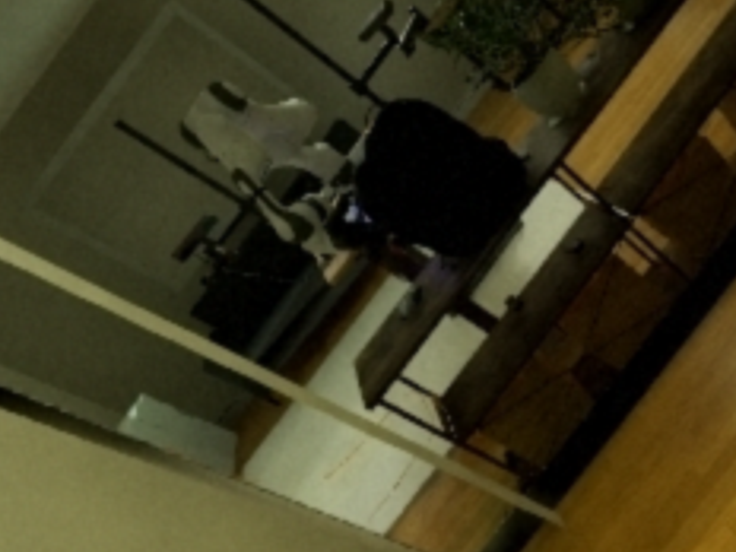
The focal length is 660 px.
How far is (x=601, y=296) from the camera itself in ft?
6.586

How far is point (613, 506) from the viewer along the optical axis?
1915 mm

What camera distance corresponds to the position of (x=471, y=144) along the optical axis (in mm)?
1801

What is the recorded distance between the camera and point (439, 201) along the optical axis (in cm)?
183.8

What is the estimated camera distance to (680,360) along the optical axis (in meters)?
2.007

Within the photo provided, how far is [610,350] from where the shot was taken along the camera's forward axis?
2.053 meters

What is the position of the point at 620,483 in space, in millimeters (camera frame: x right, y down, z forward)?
(791, 660, 1943)

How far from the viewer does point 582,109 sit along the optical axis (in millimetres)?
1866

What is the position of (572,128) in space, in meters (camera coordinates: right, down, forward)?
(0.585, -0.425, 1.846)

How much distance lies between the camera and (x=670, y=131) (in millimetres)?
1960

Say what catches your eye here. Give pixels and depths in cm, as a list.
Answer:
- green leafy plant (550, 93): 186.6 cm
- black backpack (410, 163): 180.4 cm
